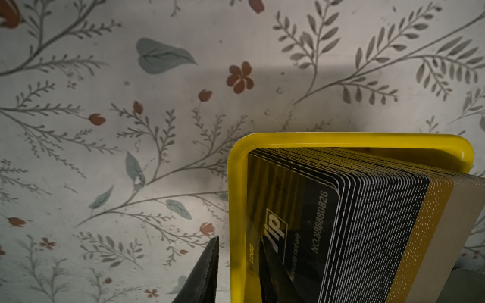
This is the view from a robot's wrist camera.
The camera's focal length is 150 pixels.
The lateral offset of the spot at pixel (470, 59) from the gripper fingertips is 13.3 cm right.
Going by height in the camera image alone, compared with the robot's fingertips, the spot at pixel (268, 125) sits higher.
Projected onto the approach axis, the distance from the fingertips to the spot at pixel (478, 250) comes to 2.3 cm.
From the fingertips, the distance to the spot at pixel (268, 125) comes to 7.5 cm.
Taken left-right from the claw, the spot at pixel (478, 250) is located 19.6 cm right.
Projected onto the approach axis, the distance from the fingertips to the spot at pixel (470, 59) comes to 3.9 cm.
